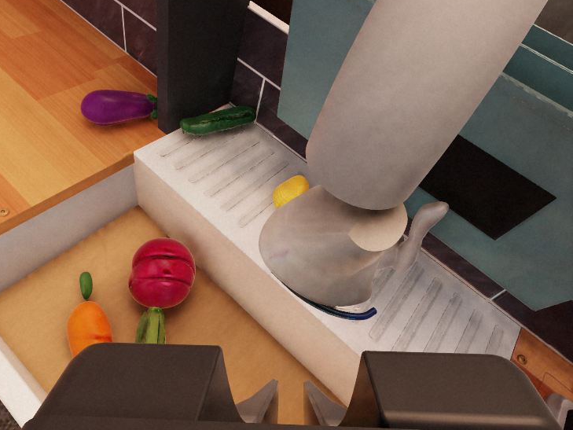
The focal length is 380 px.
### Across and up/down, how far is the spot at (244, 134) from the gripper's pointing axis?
Shift 4.6 cm left and 3.8 cm up.

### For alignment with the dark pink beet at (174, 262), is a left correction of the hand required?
yes

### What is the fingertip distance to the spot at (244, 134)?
Roughly 24.8 cm.

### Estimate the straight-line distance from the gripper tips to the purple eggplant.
25.4 cm away.

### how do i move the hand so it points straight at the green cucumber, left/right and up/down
It needs 7.3 cm left and 5.2 cm up.

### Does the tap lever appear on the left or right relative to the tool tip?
I'm going with right.

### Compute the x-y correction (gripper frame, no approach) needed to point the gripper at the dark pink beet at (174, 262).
Shift 9.0 cm left and 3.4 cm down.

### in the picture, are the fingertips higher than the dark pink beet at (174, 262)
No.

